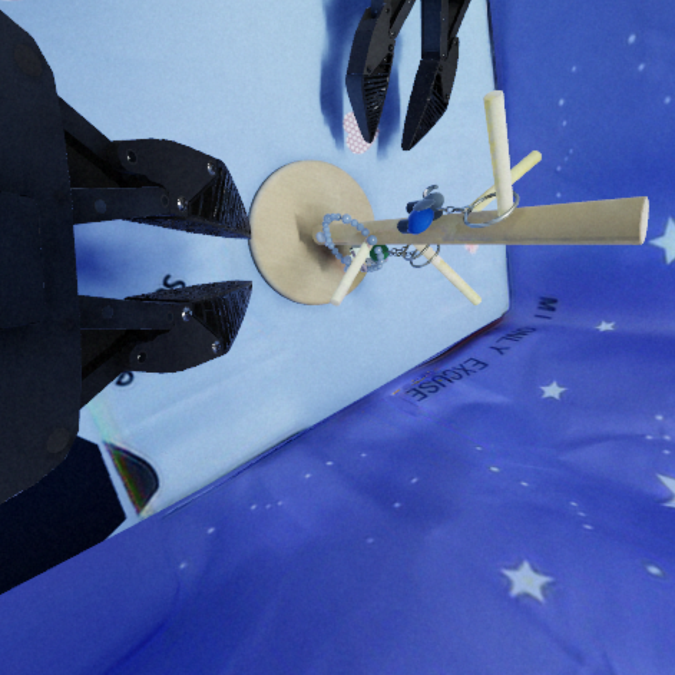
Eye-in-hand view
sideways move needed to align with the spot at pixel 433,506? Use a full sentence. The sideways correction needed to align the end effector with the spot at pixel 433,506 is 104 mm to the right.
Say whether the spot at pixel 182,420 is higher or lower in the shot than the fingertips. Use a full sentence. The spot at pixel 182,420 is lower in the shot.
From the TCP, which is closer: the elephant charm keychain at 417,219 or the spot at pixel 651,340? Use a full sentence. Between the elephant charm keychain at 417,219 and the spot at pixel 651,340, the closer to the fingers is the elephant charm keychain at 417,219.
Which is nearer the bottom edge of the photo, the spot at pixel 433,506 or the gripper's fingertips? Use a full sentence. The spot at pixel 433,506 is closer to the bottom edge than the gripper's fingertips.
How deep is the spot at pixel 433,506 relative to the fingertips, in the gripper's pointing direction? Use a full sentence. Looking down the gripper's axis, the fingertips are behind the spot at pixel 433,506 by 52 mm.
